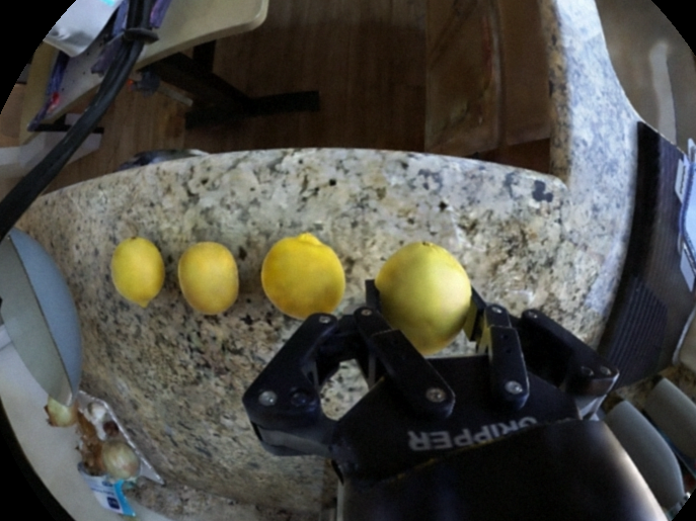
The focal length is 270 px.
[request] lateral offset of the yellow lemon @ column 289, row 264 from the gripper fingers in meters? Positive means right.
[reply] -0.082
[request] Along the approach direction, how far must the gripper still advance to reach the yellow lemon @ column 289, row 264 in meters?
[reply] 0.014
